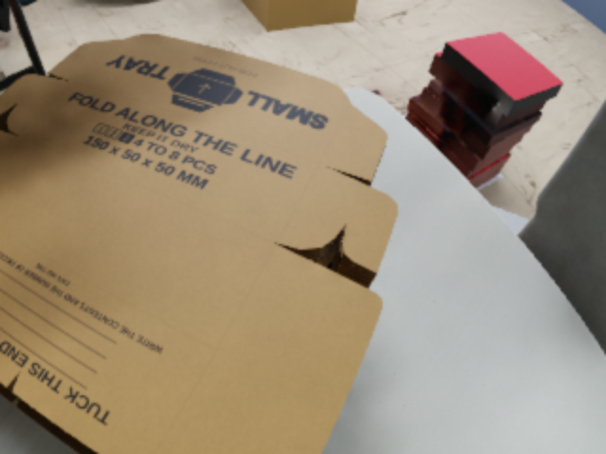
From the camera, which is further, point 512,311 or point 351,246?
point 512,311

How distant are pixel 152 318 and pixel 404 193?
0.862 ft

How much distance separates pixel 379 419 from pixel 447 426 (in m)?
0.049

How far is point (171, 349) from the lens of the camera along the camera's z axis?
0.484ft

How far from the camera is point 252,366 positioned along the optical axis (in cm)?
14.9

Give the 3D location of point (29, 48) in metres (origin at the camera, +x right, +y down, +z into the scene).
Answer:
(-0.669, -0.474, 0.888)

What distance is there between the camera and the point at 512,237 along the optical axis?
0.357 m

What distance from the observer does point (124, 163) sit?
19.3 centimetres

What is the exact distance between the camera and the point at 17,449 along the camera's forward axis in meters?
0.206

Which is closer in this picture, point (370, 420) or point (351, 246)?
point (351, 246)

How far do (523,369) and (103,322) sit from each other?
0.289m

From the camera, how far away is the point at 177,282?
16.3cm

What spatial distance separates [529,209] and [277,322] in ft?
4.964

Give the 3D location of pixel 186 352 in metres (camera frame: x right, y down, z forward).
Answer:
(-0.041, 0.045, 0.148)

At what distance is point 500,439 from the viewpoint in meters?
0.258

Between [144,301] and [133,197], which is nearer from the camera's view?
[144,301]

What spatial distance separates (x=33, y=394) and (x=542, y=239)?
440 millimetres

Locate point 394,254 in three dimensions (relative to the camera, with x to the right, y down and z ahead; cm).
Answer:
(7.0, 2.0, 32.9)

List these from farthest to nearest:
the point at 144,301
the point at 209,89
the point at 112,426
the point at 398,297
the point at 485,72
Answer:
the point at 485,72 → the point at 398,297 → the point at 209,89 → the point at 144,301 → the point at 112,426

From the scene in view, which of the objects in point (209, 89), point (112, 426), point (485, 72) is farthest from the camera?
point (485, 72)

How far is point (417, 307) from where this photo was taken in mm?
306

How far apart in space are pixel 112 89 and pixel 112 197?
3.20 inches

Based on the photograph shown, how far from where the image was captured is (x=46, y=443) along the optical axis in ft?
0.699
